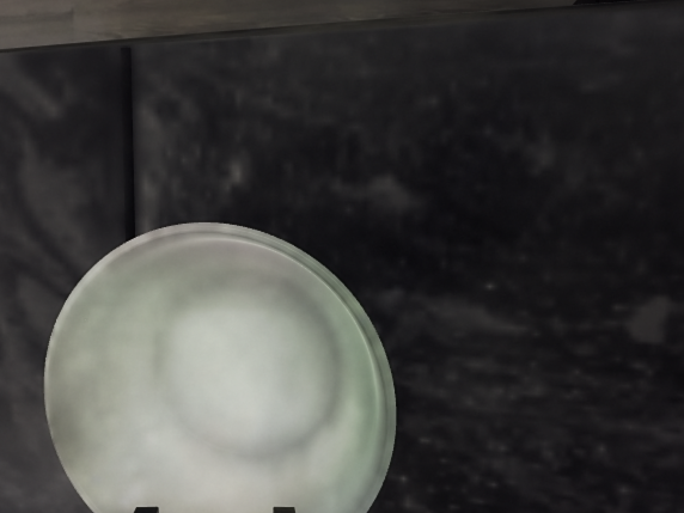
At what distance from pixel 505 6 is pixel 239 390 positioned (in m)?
1.195

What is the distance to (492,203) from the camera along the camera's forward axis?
202 millimetres

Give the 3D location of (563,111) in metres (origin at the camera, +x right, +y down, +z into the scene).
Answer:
(0.071, -0.047, 0.198)

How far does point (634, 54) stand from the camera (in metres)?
0.195

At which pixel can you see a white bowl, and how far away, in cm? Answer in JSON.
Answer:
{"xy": [211, 333], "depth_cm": 21.2}

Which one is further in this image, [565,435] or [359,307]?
[565,435]

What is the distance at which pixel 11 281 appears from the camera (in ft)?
0.720

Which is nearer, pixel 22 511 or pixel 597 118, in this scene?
pixel 597 118

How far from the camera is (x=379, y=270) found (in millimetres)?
207

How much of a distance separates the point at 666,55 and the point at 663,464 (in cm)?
13.6

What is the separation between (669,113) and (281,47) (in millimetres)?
129

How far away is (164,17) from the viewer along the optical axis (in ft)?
4.138

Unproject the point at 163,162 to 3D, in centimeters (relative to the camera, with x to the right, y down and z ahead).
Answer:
(-7.1, -3.7, 21.0)

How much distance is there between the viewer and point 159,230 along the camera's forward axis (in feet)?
0.522

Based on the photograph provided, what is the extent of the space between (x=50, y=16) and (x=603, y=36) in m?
1.452

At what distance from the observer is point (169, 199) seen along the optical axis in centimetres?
21.1

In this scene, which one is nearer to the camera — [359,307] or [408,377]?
[359,307]

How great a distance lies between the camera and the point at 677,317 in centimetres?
20.1
